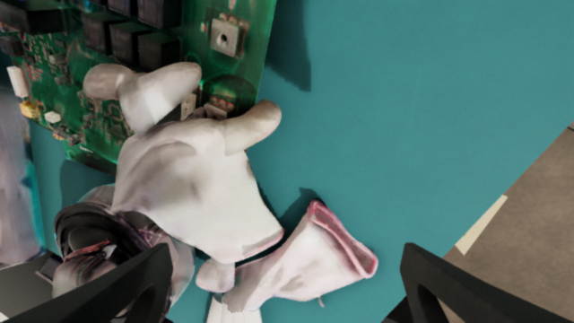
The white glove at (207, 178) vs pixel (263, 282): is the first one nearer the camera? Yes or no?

Yes

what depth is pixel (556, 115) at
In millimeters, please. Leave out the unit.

144

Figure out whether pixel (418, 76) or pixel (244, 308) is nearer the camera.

pixel (418, 76)

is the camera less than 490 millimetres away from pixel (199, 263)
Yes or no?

Yes

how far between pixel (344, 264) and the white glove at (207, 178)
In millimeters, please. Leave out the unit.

123

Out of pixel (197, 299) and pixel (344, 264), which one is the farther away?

pixel (197, 299)

